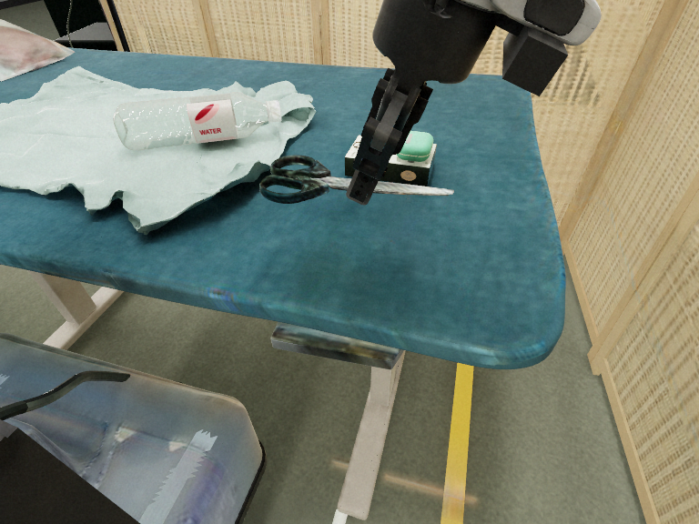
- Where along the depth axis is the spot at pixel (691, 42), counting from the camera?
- 91.9 cm
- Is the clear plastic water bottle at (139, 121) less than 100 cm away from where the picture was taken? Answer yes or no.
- yes
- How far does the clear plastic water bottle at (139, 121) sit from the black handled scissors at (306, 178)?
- 32.1 cm
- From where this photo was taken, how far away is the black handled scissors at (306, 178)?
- 37.0 cm
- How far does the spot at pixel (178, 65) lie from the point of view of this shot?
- 90.6 cm
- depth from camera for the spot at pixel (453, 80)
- 26.6 cm
